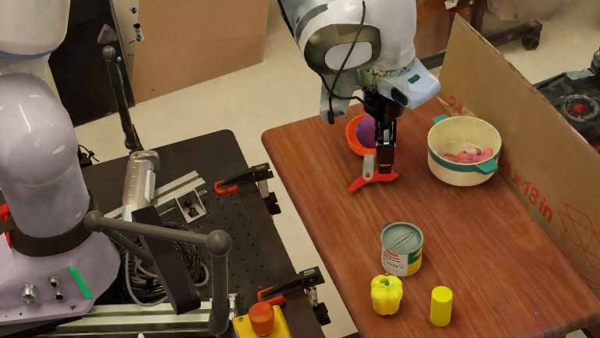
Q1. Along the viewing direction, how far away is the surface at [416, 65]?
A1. 1.28 m.

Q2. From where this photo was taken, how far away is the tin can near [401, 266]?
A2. 1.29 m.

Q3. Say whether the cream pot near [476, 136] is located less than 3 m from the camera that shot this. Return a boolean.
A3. True

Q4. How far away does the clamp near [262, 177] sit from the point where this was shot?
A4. 1.52 m.

